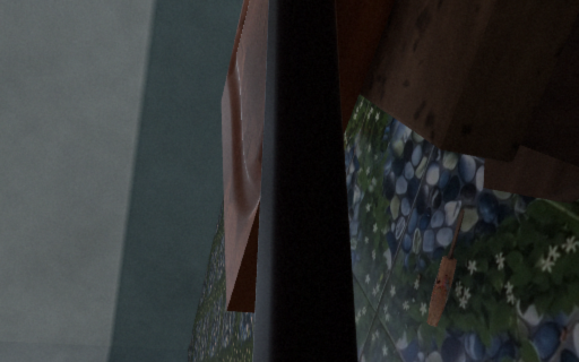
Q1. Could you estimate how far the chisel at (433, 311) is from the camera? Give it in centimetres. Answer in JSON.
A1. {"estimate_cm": 74.4}

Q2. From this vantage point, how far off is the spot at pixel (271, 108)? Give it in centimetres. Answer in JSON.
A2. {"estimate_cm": 9.6}

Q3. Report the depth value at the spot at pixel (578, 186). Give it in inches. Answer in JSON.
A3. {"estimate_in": 8.2}

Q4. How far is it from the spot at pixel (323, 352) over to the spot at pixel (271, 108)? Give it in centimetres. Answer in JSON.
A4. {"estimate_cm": 4.9}

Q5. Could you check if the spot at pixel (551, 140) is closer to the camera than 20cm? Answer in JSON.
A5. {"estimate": true}

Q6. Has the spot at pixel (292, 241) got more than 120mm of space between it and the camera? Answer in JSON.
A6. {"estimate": false}

